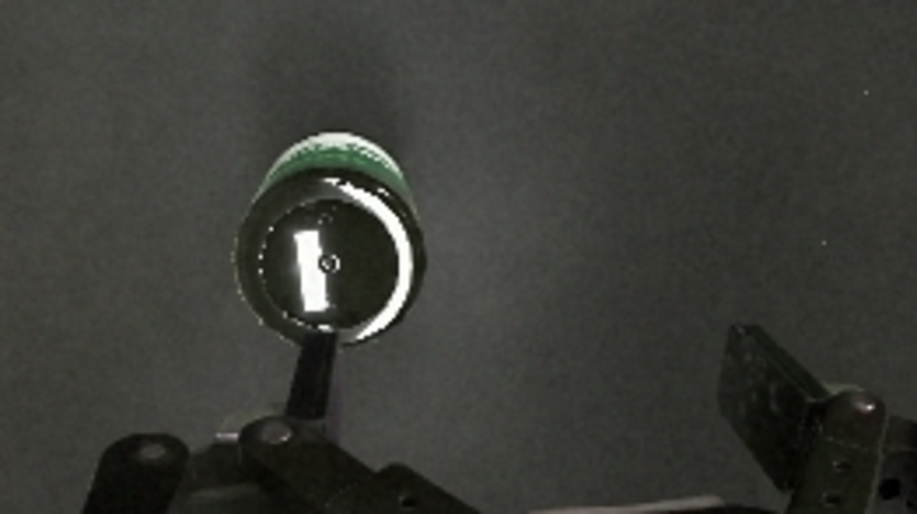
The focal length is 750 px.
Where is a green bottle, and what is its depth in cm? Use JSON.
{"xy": [327, 187], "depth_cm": 23.5}
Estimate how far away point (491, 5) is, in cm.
33.0
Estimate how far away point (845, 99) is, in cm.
34.6
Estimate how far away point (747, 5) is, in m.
0.33
